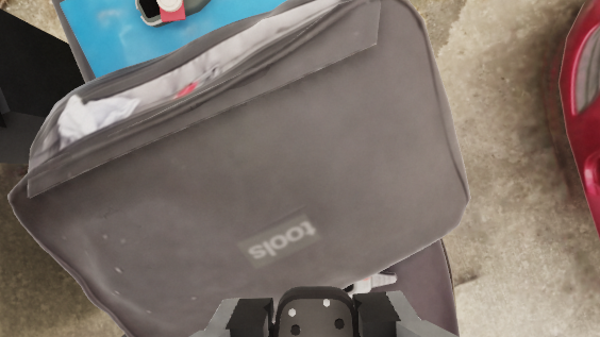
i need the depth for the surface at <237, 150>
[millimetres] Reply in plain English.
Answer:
Maybe 121 millimeters.
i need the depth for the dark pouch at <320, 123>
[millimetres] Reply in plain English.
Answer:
Maybe 126 millimeters.
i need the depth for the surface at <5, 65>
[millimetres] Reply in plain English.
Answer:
Maybe 316 millimeters.
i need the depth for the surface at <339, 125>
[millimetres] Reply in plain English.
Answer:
Maybe 128 millimeters.
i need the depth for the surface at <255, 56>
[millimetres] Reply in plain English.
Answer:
Maybe 128 millimeters.
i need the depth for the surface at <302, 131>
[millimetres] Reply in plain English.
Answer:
Maybe 125 millimeters.
